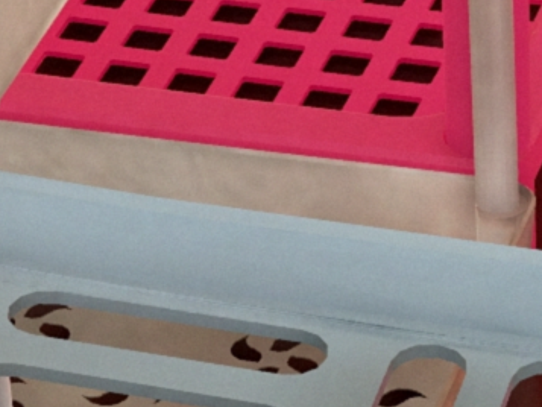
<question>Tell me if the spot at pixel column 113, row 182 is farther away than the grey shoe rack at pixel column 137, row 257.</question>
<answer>yes</answer>
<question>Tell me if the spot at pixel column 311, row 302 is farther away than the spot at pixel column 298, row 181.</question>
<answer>no</answer>
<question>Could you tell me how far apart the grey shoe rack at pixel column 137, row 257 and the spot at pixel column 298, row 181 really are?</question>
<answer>18.9 inches</answer>
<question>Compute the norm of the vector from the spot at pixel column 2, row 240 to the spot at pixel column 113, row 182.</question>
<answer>19.4 inches</answer>
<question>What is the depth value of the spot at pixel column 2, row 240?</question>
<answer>24.9 inches</answer>
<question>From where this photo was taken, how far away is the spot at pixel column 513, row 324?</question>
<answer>24.1 inches</answer>
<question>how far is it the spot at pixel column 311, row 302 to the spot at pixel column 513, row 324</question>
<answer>1.3 inches</answer>
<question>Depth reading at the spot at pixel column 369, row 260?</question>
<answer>24.4 inches</answer>
